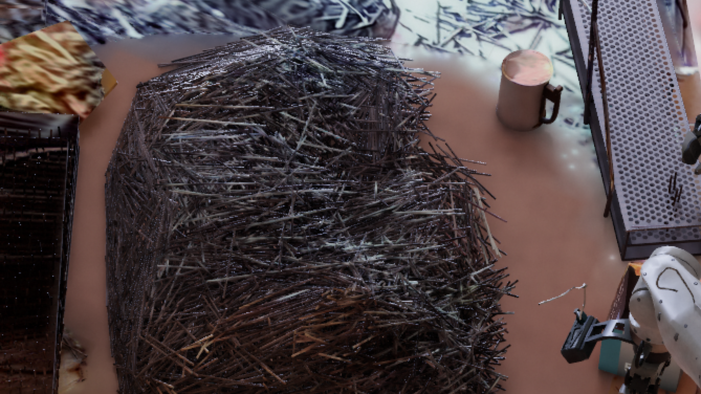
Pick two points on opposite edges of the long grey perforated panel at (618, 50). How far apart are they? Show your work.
True size ≈ 16.3 cm
Opposite edges: (574, 63), (666, 38)
Size in pixels = √((666 - 574)² + (63 - 38)²) = 95 px
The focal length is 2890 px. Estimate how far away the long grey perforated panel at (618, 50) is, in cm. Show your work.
Depth = focal length · true size / size in pixels = 2890 · 16.3 / 95 = 495.9 cm
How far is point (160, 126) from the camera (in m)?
4.526
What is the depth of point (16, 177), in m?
4.375
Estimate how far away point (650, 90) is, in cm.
471.6
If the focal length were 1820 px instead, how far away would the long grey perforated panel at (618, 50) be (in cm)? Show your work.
Depth = focal length · true size / size in pixels = 1820 · 16.3 / 95 = 312.3 cm
